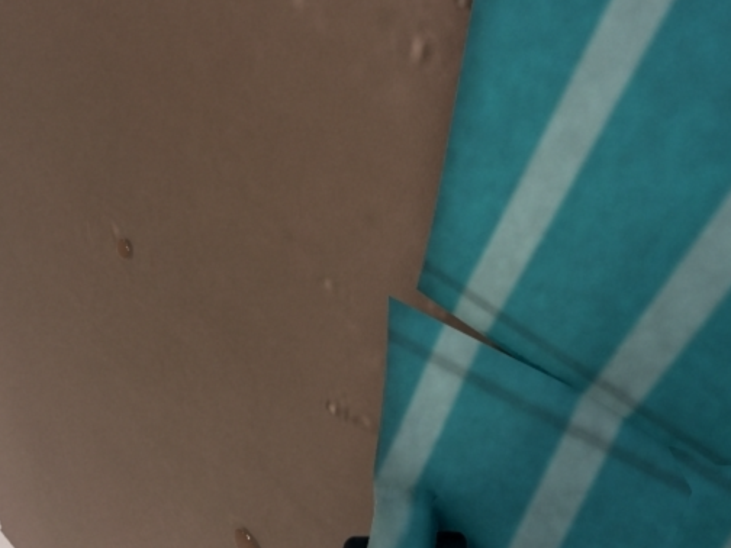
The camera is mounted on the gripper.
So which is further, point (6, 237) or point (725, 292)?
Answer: point (6, 237)
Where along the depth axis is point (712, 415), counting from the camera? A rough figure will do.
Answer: about 0.08 m
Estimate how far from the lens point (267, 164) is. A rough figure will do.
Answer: about 0.14 m
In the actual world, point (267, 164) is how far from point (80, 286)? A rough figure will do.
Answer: about 0.14 m
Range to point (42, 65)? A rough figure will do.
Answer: about 0.19 m
